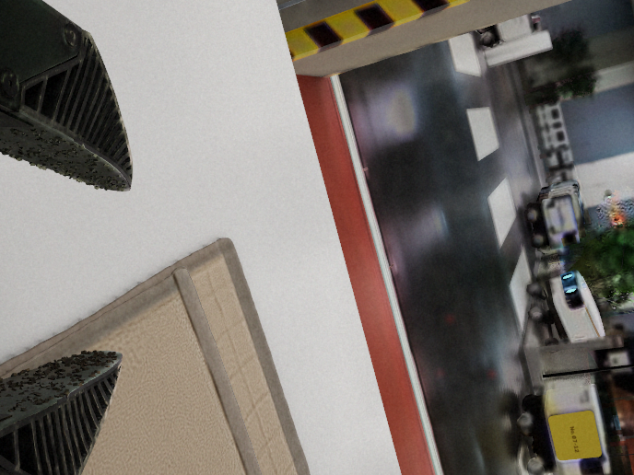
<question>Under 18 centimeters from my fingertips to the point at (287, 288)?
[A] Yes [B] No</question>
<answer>[B]</answer>
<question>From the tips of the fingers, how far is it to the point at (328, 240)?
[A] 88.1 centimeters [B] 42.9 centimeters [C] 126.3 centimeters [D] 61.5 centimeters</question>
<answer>[B]</answer>
